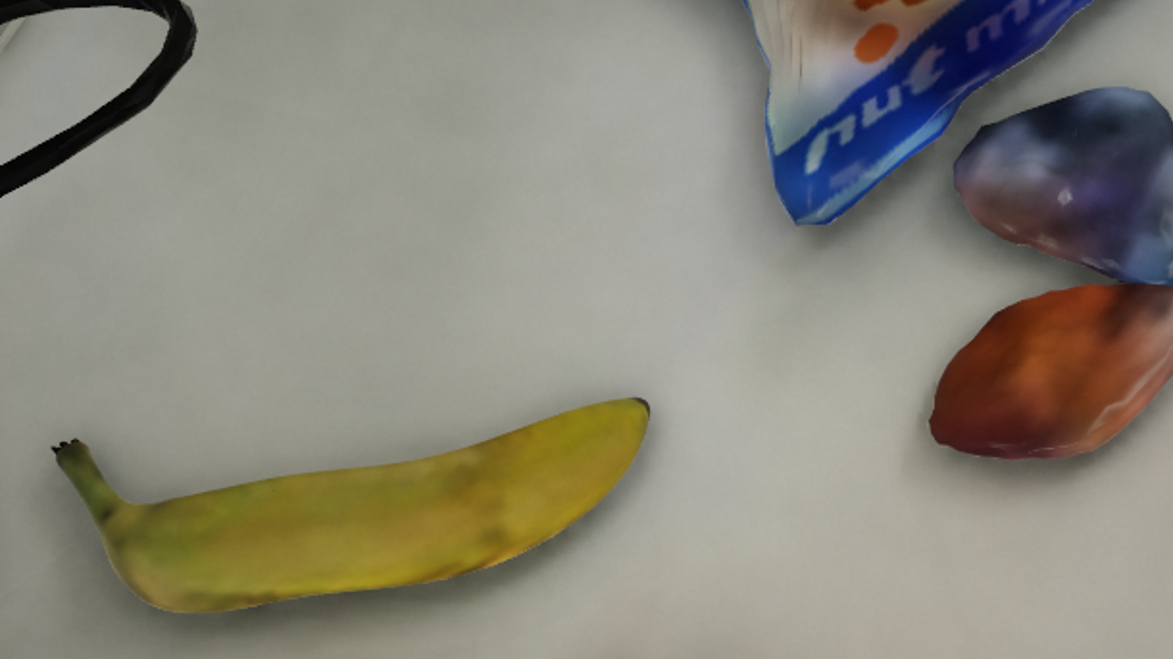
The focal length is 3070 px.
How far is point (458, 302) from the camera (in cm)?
97.0
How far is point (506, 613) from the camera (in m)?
0.901
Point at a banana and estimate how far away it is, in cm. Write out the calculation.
Position in the image: (249, 552)
Edge pixels: (96, 529), (611, 491)
Span in pixels = √((611 − 96)² + (529 − 491)²) = 516 px
True span ≈ 15.4 cm
Distance from the camera = focal length × true span ÷ span in pixels = 3070 × 15.4 ÷ 516 = 91.6 cm
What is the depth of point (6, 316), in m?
0.997
